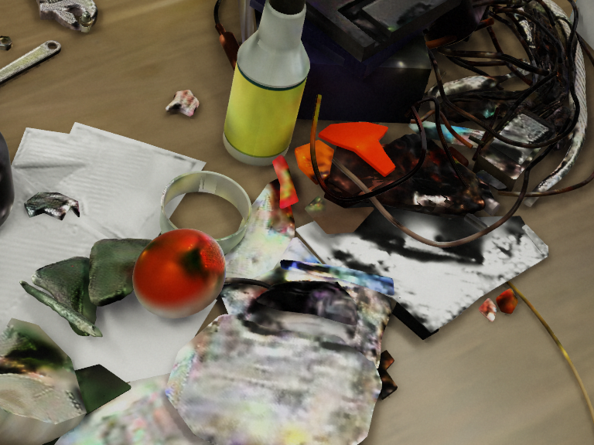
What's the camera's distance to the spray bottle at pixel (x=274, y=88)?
123.0 centimeters

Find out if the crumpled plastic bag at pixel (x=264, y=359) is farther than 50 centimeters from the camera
yes

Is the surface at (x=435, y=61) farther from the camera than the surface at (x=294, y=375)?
yes

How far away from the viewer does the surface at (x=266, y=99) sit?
124.1 centimeters

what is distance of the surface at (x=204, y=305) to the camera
115.8 centimeters

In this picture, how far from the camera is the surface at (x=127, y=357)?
114.6 centimeters

